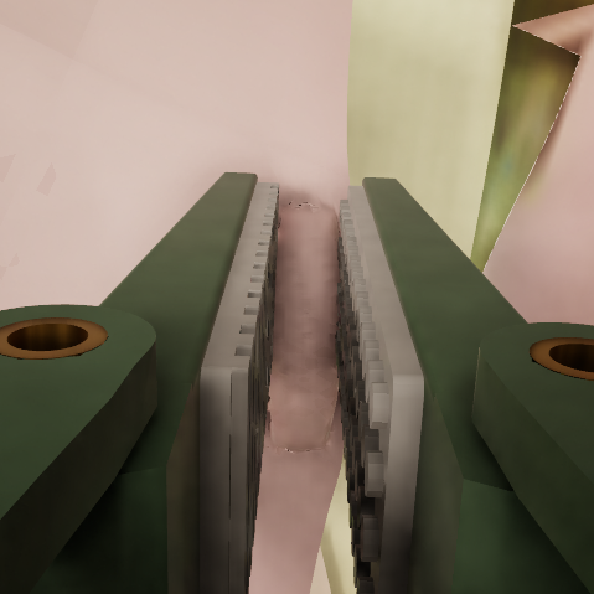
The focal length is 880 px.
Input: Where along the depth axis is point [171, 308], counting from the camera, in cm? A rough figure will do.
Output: The camera is 6 centimeters from point [171, 308].
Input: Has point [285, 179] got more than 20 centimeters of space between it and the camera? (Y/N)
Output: N
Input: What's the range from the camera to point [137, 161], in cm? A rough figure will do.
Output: I'd estimate 12 centimeters.
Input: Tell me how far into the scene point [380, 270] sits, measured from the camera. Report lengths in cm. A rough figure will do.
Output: The camera is 8 centimeters from point [380, 270].
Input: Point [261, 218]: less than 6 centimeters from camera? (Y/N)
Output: N
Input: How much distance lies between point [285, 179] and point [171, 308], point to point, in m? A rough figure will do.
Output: Roughly 0.07 meters in a straight line.
